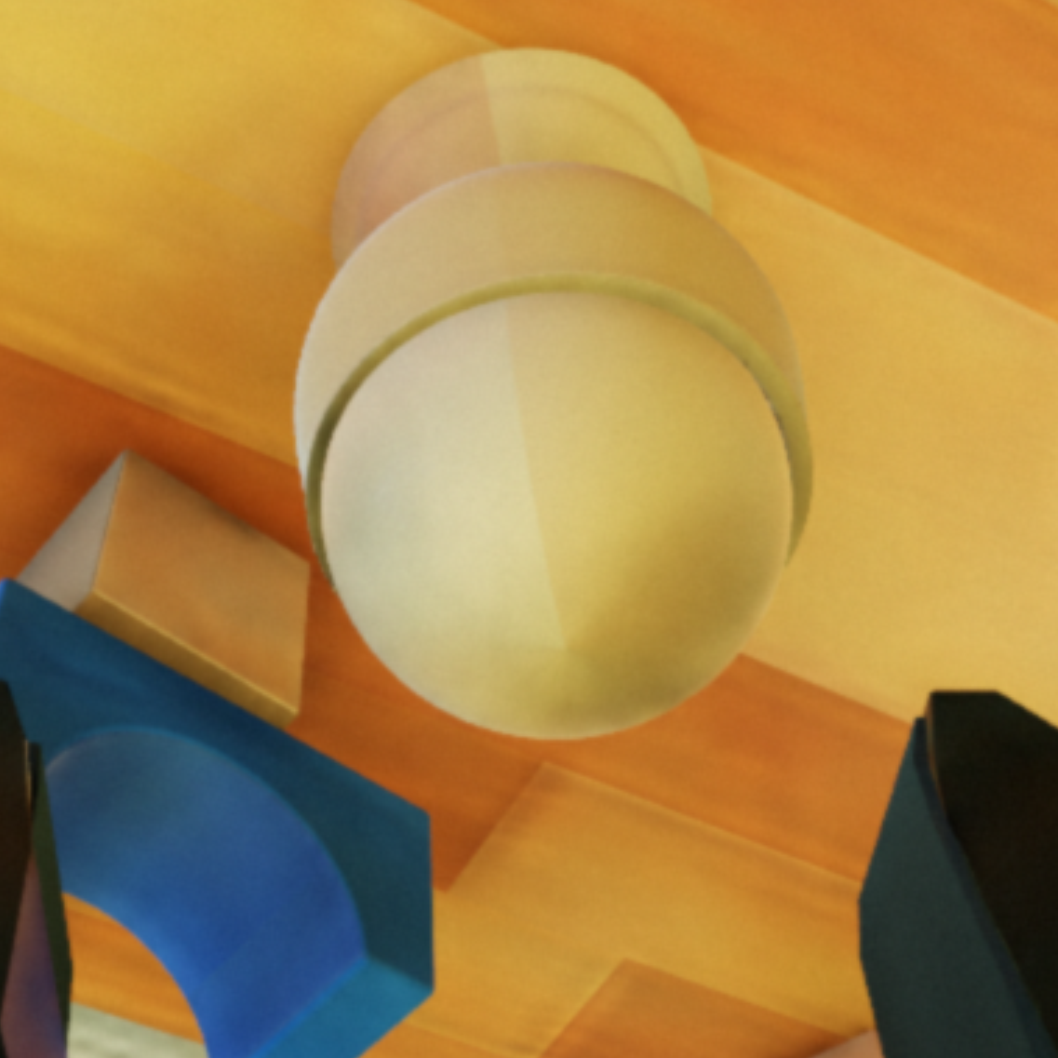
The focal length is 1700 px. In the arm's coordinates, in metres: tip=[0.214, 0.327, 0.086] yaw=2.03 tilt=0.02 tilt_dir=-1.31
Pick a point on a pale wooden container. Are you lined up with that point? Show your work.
Pale wooden container: pixel (618, 202)
Where the gripper would land: (461, 621)
Offset right in the image ≈ 0.014 m
Offset up in the image ≈ 0.021 m
Image right, in the arm's axes = (cos(yaw), sin(yaw)) = (cos(2.03), sin(2.03)) = (-0.443, 0.896)
Image up, in the arm's axes = (-sin(yaw), cos(yaw)) = (-0.896, -0.443)
Move = offset right × image right + offset up × image up = 0.014 × (-0.443, 0.896) + 0.021 × (-0.896, -0.443) = (-0.025, 0.003) m
Goal = tip + move = (0.214, 0.327) + (-0.025, 0.003) = (0.189, 0.330) m
Length of the move = √((-0.025)² + 0.003²) = 0.025 m
Lined up (within 0.02 m)? 0.025 ≥ 0.02, so no
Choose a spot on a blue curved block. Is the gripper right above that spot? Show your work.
Blue curved block: pixel (344, 869)
Where the gripper would land: (461, 621)
Offset right in the image ≈ -0.010 m
Offset up in the image ≈ -0.057 m
Image right, in the arm's axes = (cos(yaw), sin(yaw)) = (cos(2.03), sin(2.03)) = (-0.443, 0.896)
Image up, in the arm's axes = (-sin(yaw), cos(yaw)) = (-0.896, -0.443)
Move = offset right × image right + offset up × image up = -0.010 × (-0.443, 0.896) + (-0.057) × (-0.896, -0.443) = (0.056, 0.016) m
Goal = tip + move = (0.214, 0.327) + (0.056, 0.016) = (0.270, 0.343) m
Length of the move = √(0.056² + 0.016²) = 0.058 m
Lined up (within 0.02 m)? 0.058 ≥ 0.02, so no
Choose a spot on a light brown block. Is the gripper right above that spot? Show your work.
Light brown block: pixel (210, 573)
Where the gripper would land: (461, 621)
Offset right in the image ≈ -0.027 m
Offset up in the image ≈ -0.040 m (measured parallel to the ground, though from here the point appears above the landing spot)
Image right, in the arm's axes = (cos(yaw), sin(yaw)) = (cos(2.03), sin(2.03)) = (-0.443, 0.896)
Image up, in the arm's axes = (-sin(yaw), cos(yaw)) = (-0.896, -0.443)
Move = offset right × image right + offset up × image up = -0.027 × (-0.443, 0.896) + (-0.040) × (-0.896, -0.443) = (0.048, -0.006) m
Goal = tip + move = (0.214, 0.327) + (0.048, -0.006) = (0.262, 0.321) m
Length of the move = √(0.048² + (-0.006)²) = 0.048 m
Lined up (within 0.02 m)? 0.048 ≥ 0.02, so no
